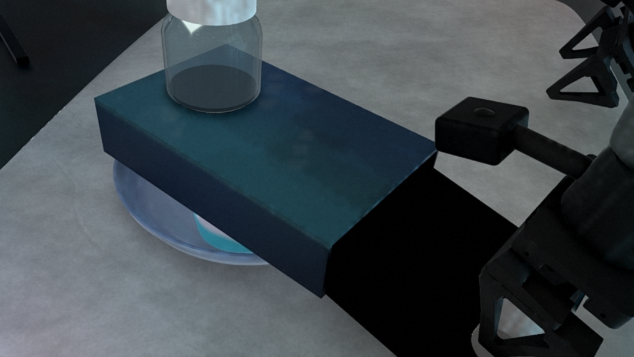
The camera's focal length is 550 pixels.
From the viewpoint of this photo, the clear jar near (218,54) is forty-one centimetres away.
Between the spot at pixel (577,250) and the spot at pixel (338,178), the object deeper in the scene is the spot at pixel (338,178).
From where the picture was taken, the spot at pixel (280,199) is about thirty-seven centimetres away.
Relative to the camera, the spot at pixel (436,238) sits at a depth of forty-three centimetres.
